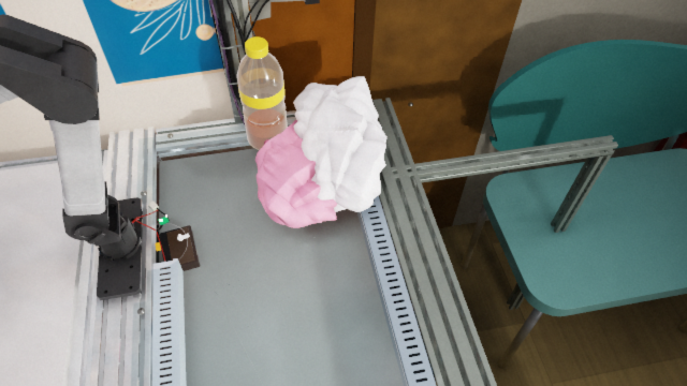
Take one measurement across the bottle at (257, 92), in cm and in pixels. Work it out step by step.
Actual size: about 8.3 cm
Opposite edges: (239, 95), (284, 89)
Apparent size = sqrt((284 - 239)^2 + (95 - 89)^2) = 45 px
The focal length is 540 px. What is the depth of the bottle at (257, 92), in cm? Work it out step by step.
Depth = focal length * actual size / apparent size = 540 * 8.3 / 45 = 99.6 cm
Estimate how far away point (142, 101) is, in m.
1.09
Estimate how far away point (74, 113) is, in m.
0.66
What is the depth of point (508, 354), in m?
1.55
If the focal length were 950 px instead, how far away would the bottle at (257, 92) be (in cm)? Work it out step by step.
Depth = focal length * actual size / apparent size = 950 * 8.3 / 45 = 175.2 cm
